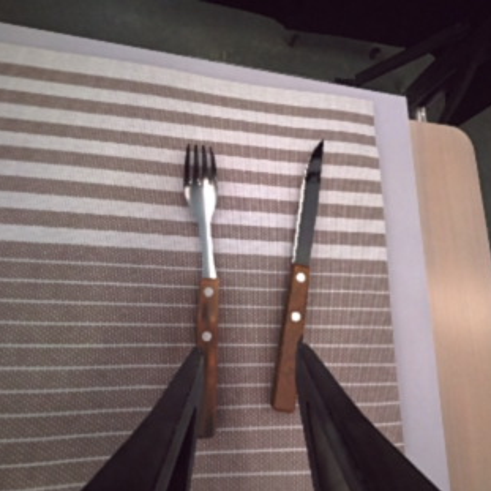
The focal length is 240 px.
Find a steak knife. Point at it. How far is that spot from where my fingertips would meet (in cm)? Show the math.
Where the fingertips would meet: pixel (249, 355), depth ~ 9.7 cm
Steak knife: pixel (286, 367), depth ~ 15.7 cm
Forward = object depth - fingertip depth = 15.7 - 9.7 = 6.0 cm
Right of the fingertips ~ 2.6 cm
Down from the fingertips ~ 3.4 cm
Total distance = sqrt(forward**2 + right**2 + down**2) = sqrt(6.0**2 + 2.6**2 + 3.4**2) = 7.4 cm
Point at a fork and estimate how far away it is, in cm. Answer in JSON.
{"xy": [209, 314], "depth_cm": 15.3}
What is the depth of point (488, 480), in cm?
19.7
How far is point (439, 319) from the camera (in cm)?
21.7
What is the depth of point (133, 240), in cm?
16.7
